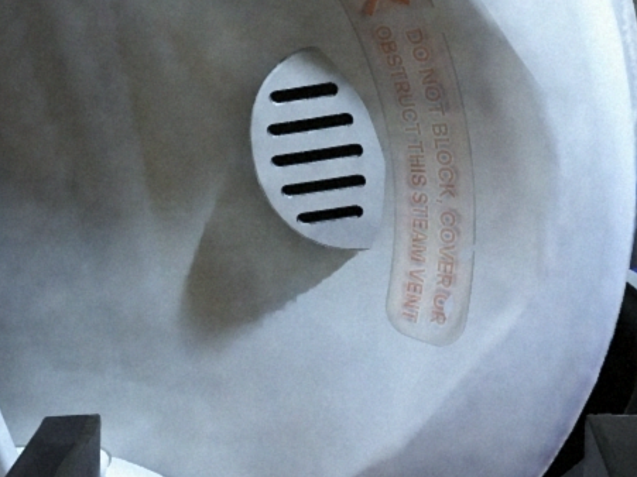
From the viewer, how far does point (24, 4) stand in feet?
0.850

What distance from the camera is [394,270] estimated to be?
263mm

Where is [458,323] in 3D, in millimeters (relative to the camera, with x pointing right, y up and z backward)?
(25, -15, -262)

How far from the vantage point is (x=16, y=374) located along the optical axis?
304mm

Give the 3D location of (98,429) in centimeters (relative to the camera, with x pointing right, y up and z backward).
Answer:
(-2.7, -2.3, -17.8)

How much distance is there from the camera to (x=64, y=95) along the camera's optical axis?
0.267 m

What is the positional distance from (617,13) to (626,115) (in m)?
0.017

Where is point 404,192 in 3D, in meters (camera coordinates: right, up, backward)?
(0.015, 0.008, -0.256)

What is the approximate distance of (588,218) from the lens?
0.818 feet

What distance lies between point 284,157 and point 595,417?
95 mm

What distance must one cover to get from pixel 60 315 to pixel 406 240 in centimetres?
7.7

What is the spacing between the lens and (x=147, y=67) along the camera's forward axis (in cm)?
25.9

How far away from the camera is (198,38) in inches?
9.92

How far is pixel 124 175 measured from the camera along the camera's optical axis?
27.3 cm

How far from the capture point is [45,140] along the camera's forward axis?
10.78 inches
